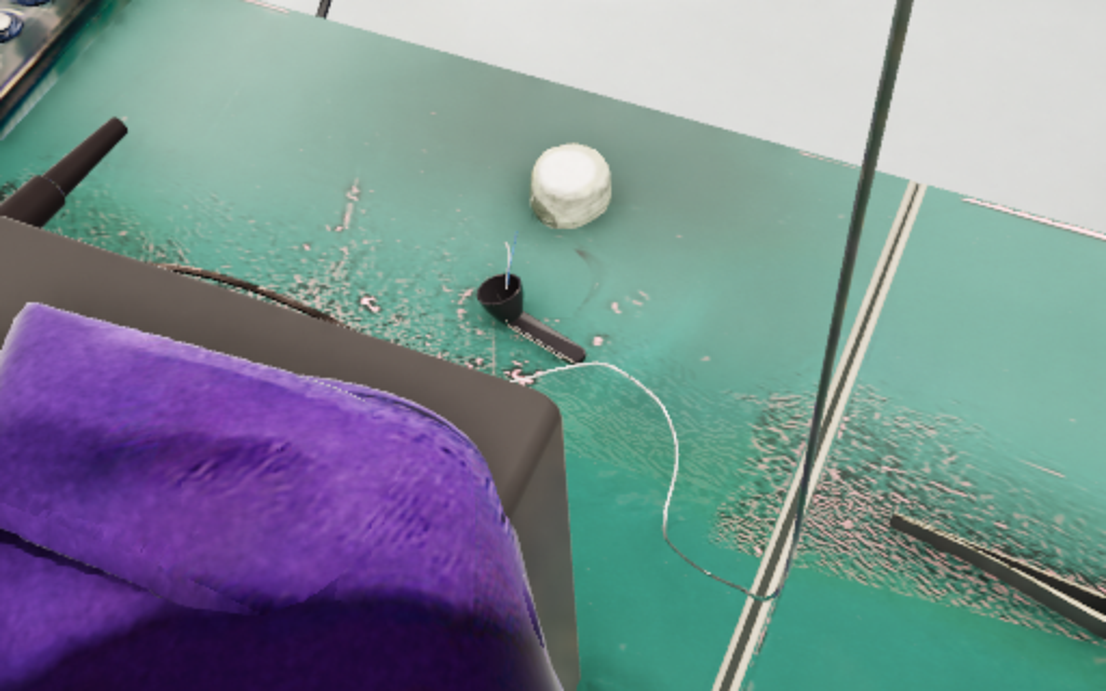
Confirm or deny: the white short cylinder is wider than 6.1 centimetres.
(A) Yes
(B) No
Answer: B
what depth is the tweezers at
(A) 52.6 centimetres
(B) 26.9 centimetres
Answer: B
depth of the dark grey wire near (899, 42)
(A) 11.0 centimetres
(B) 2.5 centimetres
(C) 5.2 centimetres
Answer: C
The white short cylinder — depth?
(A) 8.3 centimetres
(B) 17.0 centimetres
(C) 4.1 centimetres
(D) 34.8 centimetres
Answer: D
